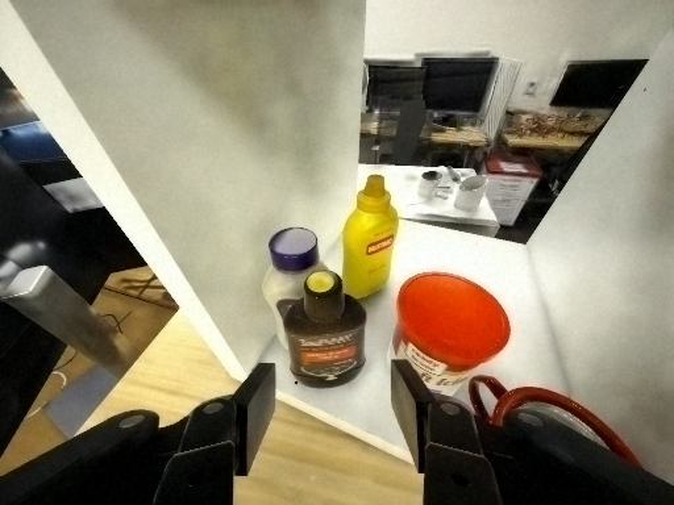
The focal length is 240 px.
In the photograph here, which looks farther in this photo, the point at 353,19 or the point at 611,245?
the point at 353,19

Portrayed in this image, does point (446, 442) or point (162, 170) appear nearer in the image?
point (446, 442)

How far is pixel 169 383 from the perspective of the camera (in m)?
0.307

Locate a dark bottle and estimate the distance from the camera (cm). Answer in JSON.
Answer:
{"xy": [311, 349], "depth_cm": 20.8}

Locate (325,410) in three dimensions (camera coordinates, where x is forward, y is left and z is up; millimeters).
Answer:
(249, 12, -165)

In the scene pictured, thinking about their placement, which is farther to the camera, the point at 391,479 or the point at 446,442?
the point at 391,479

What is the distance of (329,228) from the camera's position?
412 mm

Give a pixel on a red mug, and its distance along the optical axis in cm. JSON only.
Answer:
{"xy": [527, 395], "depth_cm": 19.1}

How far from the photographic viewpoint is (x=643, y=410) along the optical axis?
18.5 cm

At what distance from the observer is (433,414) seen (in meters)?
0.066

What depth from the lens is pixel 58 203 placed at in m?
0.551

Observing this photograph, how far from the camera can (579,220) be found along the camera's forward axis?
0.316 meters

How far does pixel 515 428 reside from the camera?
0.198 ft

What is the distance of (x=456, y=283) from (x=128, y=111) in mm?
259

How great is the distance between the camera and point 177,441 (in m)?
0.064

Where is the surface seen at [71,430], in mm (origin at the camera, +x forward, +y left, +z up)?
(516, 571, -384)

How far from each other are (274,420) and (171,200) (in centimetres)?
26.3

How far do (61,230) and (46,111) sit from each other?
25.04 inches

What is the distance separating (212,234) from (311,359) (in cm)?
14.0
